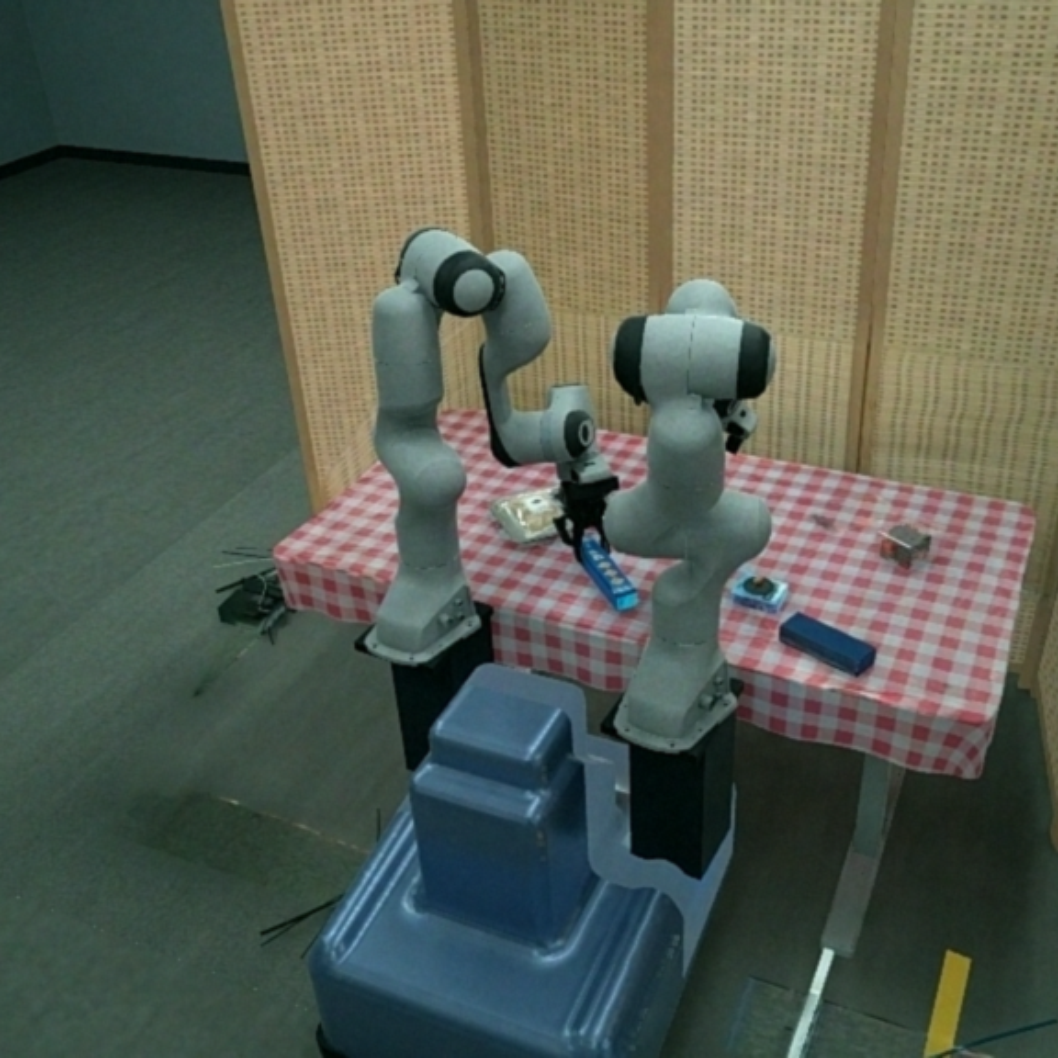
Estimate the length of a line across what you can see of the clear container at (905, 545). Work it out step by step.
Actual size ≈ 14.6 cm
Opposite edges: (878, 558), (947, 527)
Size in the image = √((947 - 878)² + (558 - 527)²) = 76 px
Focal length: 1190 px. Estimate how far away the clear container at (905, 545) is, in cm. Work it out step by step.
Depth = focal length · actual size / size in the image = 1190 · 14.6 / 76 = 228.6 cm
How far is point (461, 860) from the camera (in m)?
1.973
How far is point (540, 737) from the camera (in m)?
1.897
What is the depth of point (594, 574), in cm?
225.5
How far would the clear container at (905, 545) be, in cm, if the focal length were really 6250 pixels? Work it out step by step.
Depth = focal length · actual size / size in the image = 6250 · 14.6 / 76 = 1200.7 cm
